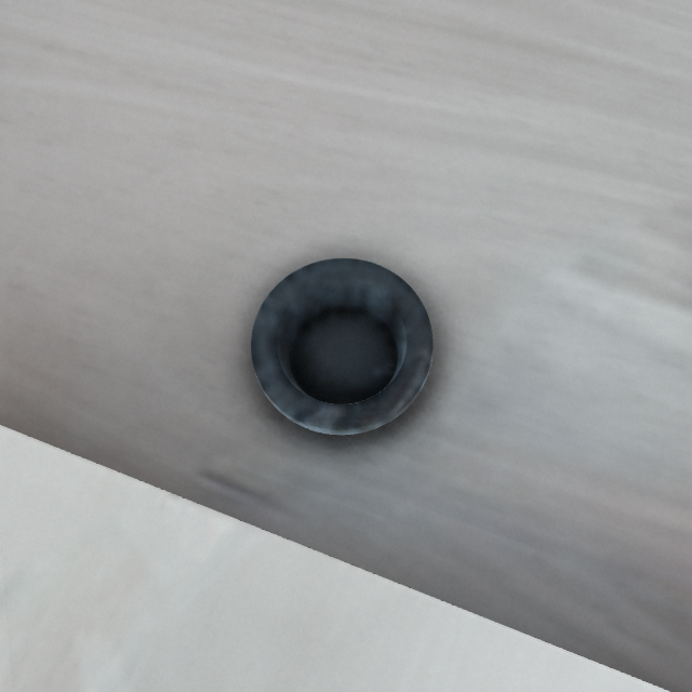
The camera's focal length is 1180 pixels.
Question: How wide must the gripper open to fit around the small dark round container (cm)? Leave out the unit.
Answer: 4.0

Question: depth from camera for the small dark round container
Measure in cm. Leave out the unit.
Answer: 27.3

